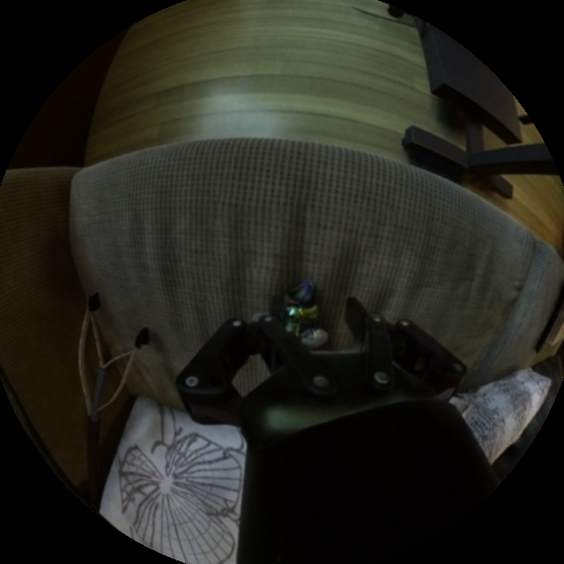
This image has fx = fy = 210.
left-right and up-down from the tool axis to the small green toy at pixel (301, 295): left by 0.9 cm; up by 0.2 cm
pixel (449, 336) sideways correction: right by 22.2 cm
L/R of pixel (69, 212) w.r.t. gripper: left
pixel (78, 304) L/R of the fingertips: left
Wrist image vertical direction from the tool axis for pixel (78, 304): down
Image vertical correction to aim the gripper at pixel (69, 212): up
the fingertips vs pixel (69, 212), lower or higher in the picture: lower
